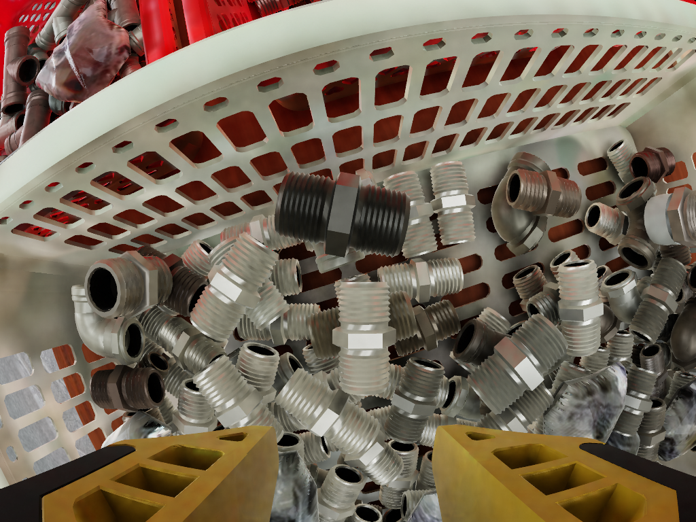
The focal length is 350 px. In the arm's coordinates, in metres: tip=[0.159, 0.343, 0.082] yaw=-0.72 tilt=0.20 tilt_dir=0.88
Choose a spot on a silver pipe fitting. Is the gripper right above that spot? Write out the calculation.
Silver pipe fitting: at (359, 347)
Where the gripper would land: (352, 382)
Gap right in the image ~ 0.002 m
Gap up in the image ~ 0.014 m
Image right, in the arm's axes = (cos(yaw), sin(yaw)) = (cos(-0.72), sin(-0.72)) = (0.752, -0.659)
Image up, in the arm's axes = (-sin(yaw), cos(yaw)) = (0.659, 0.752)
Move = gap right * image right + gap up * image up = 0.002 * (0.752, -0.659) + 0.014 * (0.659, 0.752) = (0.011, 0.009) m
Goal = tip + move = (0.159, 0.343) + (0.011, 0.009) = (0.170, 0.352) m
Distance to move = sqrt(0.011**2 + 0.009**2) = 0.014 m
Lined up (within 0.02 m)? 0.014 < 0.02, so yes
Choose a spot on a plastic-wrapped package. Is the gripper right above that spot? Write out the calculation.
Plastic-wrapped package: at (102, 41)
Where the gripper would land: (352, 382)
Gap right in the image ~ -0.158 m
Gap up in the image ~ 0.183 m
Image right, in the arm's axes = (cos(yaw), sin(yaw)) = (cos(-0.72), sin(-0.72)) = (0.752, -0.659)
Image up, in the arm's axes = (-sin(yaw), cos(yaw)) = (0.659, 0.752)
Move = gap right * image right + gap up * image up = -0.158 * (0.752, -0.659) + 0.183 * (0.659, 0.752) = (0.002, 0.242) m
Goal = tip + move = (0.159, 0.343) + (0.002, 0.242) = (0.161, 0.585) m
Distance to move = sqrt(0.002**2 + 0.242**2) = 0.242 m
Lined up (within 0.02 m)? 0.242 >= 0.02, so no
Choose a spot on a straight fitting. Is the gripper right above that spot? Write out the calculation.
Straight fitting: at (342, 200)
Where the gripper would land: (352, 382)
Gap right in the image ~ -0.004 m
Gap up in the image ~ 0.065 m
Image right, in the arm's axes = (cos(yaw), sin(yaw)) = (cos(-0.72), sin(-0.72)) = (0.752, -0.659)
Image up, in the arm's axes = (-sin(yaw), cos(yaw)) = (0.659, 0.752)
Move = gap right * image right + gap up * image up = -0.004 * (0.752, -0.659) + 0.065 * (0.659, 0.752) = (0.040, 0.052) m
Goal = tip + move = (0.159, 0.343) + (0.040, 0.052) = (0.199, 0.395) m
Distance to move = sqrt(0.040**2 + 0.052**2) = 0.066 m
Lined up (within 0.02 m)? 0.066 >= 0.02, so no
